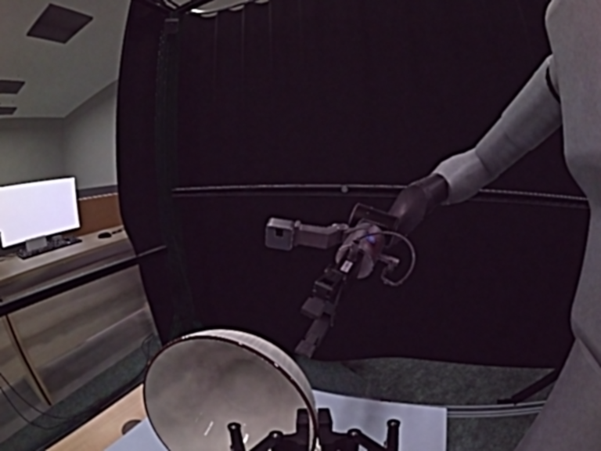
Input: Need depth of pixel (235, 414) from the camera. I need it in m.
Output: 0.175 m.
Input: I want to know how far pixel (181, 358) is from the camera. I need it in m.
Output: 0.166 m.
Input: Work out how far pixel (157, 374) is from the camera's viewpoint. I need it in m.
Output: 0.146 m.
